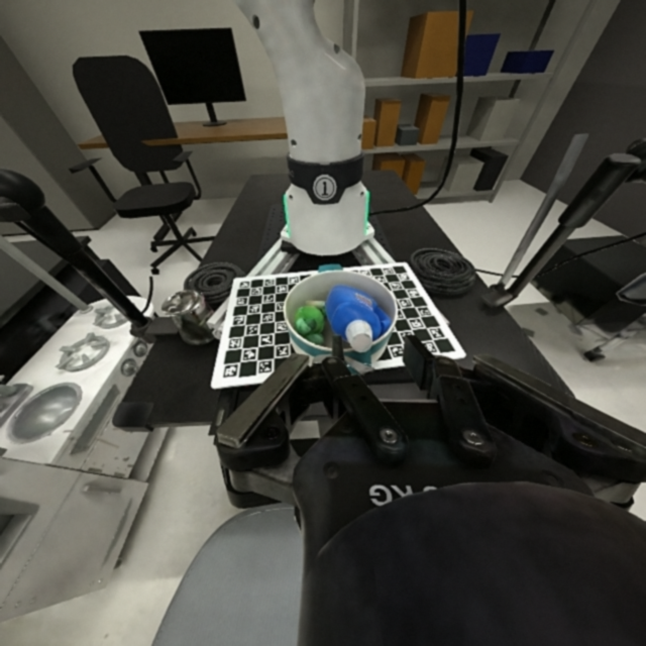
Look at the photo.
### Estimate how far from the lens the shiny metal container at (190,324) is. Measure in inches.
12.9

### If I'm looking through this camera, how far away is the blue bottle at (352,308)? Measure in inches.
8.6

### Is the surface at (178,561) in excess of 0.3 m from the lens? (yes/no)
Yes.

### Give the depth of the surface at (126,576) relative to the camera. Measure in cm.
73.2

